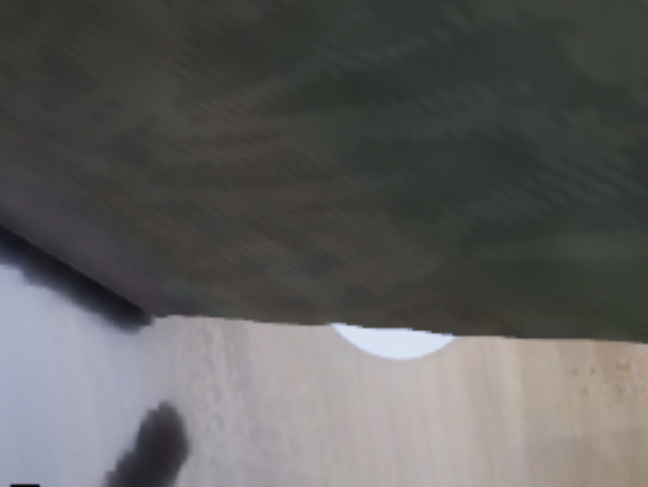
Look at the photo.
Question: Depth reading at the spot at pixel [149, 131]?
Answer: 11.8 centimeters

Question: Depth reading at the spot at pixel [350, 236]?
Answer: 12.1 centimeters

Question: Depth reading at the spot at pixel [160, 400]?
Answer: 24.0 centimeters

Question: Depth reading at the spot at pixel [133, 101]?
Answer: 11.2 centimeters

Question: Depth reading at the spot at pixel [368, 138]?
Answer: 9.3 centimeters

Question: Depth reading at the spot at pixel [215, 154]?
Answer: 11.6 centimeters

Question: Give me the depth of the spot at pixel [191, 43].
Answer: 9.1 centimeters

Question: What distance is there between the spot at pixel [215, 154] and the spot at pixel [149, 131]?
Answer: 1.0 centimeters

